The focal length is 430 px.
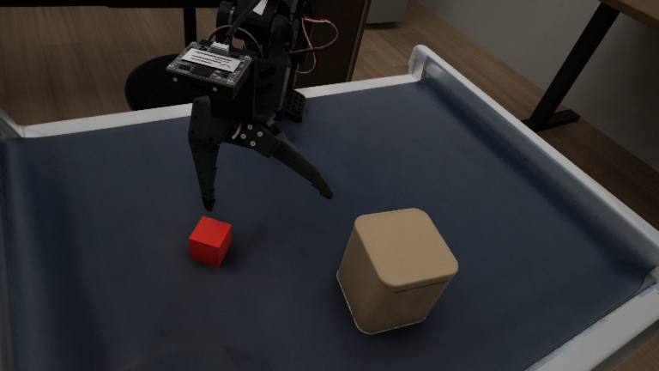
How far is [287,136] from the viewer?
0.57 metres

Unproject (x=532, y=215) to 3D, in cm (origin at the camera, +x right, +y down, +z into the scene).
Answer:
(25.8, 3.9, 54.8)

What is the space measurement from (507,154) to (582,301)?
241mm

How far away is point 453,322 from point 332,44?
282mm

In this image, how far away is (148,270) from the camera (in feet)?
1.28

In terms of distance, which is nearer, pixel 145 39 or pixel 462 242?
pixel 462 242

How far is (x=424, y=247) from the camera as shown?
1.202ft

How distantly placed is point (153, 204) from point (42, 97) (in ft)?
5.03

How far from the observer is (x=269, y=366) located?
1.150 feet

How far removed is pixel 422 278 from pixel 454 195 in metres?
0.23

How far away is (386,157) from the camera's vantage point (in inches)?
22.72

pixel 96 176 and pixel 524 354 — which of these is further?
pixel 96 176

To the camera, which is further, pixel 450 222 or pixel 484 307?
pixel 450 222

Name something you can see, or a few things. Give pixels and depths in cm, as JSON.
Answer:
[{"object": "red cube", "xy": [213, 243], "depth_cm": 38.9}, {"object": "beige container", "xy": [416, 260], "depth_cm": 35.5}]

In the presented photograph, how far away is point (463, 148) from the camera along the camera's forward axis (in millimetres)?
628

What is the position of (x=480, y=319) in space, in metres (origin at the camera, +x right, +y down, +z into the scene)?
(0.147, 0.131, 0.421)

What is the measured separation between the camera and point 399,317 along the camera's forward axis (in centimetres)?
37.9

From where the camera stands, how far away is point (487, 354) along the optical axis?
0.40m
